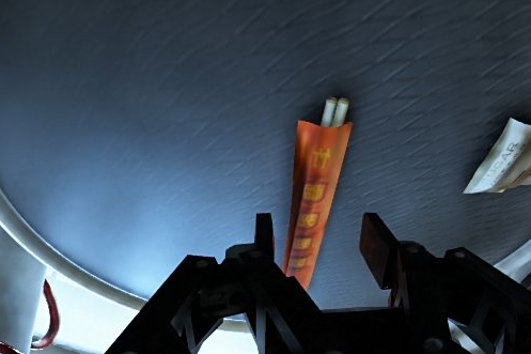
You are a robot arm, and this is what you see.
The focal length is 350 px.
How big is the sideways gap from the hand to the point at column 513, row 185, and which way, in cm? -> That's 13 centimeters right.
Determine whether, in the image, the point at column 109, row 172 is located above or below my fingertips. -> The point at column 109, row 172 appears above the fingertips in the image.
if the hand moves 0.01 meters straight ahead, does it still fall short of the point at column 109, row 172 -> yes
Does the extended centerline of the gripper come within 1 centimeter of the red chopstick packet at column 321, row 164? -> no
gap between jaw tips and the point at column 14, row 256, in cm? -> Close to 27 centimeters.
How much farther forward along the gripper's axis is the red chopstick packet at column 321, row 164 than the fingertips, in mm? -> About 7 millimeters along the axis.
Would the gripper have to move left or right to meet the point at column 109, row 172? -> From what I can see, left.
